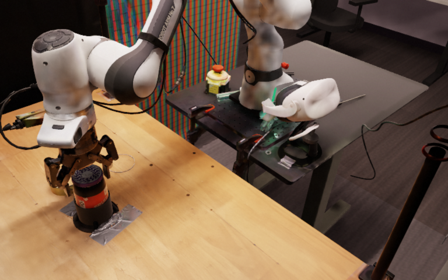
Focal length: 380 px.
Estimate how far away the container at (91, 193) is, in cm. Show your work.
Real size ≈ 7.1 cm
Edge pixels: (75, 197), (107, 190)
Size in pixels = √((107 - 75)² + (197 - 190)²) = 33 px
Distance = focal length · real size / size in pixels = 380 · 7.1 / 33 = 81.8 cm
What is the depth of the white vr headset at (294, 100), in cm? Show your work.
Real size ≈ 22.6 cm
Edge pixels: (262, 103), (340, 97)
Size in pixels = √((340 - 262)² + (103 - 97)²) = 78 px
Distance = focal length · real size / size in pixels = 380 · 22.6 / 78 = 110.1 cm
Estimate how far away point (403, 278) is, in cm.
182.4
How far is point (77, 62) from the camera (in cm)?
66.5
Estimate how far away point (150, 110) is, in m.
2.02
